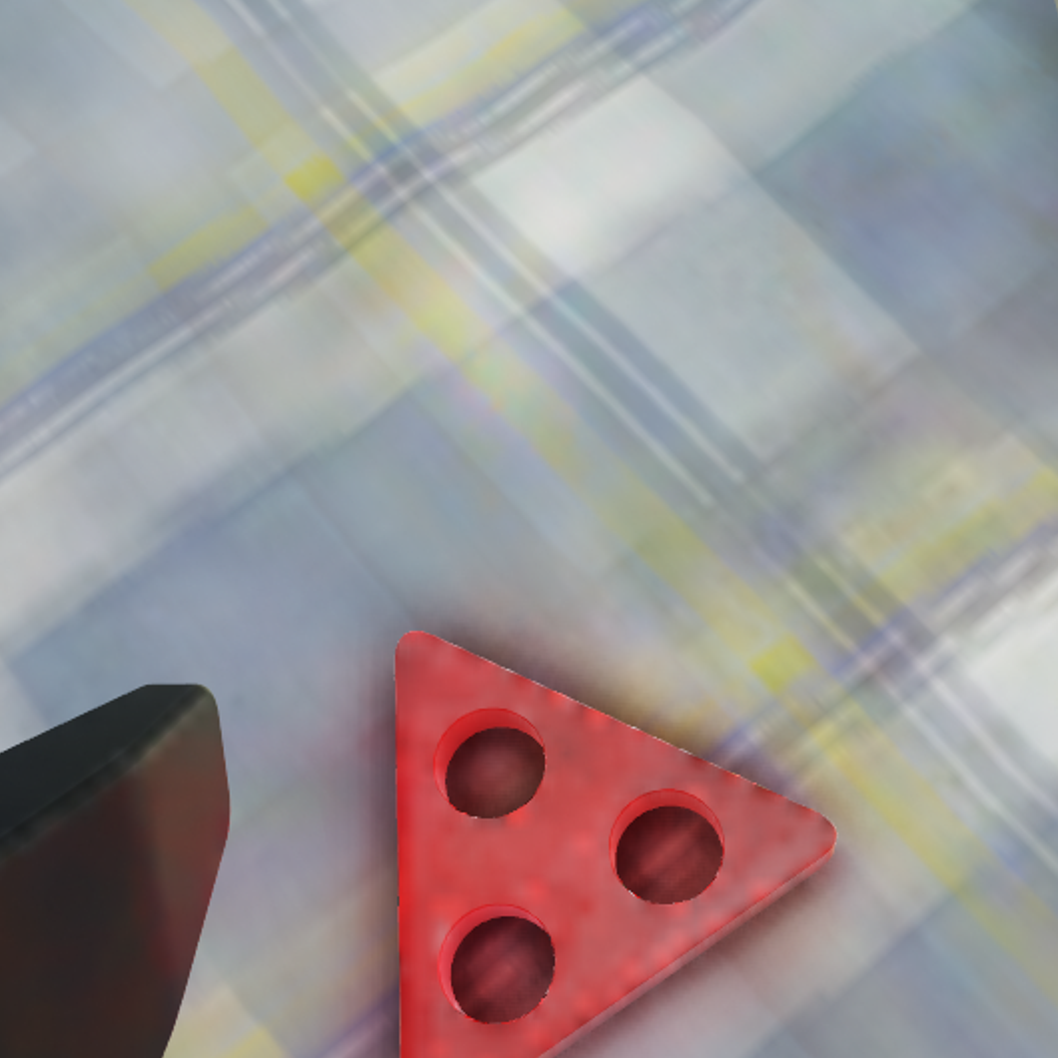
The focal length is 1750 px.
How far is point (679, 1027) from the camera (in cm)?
18.8
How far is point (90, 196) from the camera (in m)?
0.231
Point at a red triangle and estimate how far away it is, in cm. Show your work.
Pixel: (581, 897)
Edge pixels: (397, 883), (808, 877)
Apparent size = √((808 − 397)² + (883 − 877)²) = 411 px
True size ≈ 4.4 cm
Depth = focal length × true size / apparent size = 1750 × 4.4 / 411 = 18.7 cm
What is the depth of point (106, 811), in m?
0.092
